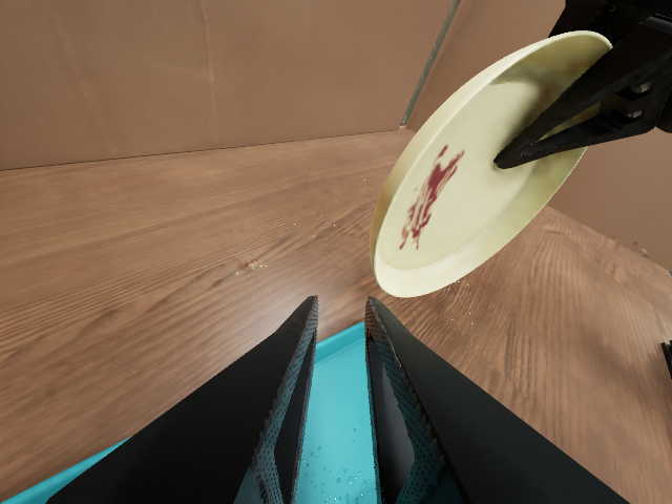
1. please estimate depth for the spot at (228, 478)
2.8 cm.
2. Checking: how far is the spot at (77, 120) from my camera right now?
28.4 cm.
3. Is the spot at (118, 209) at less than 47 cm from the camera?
Yes.
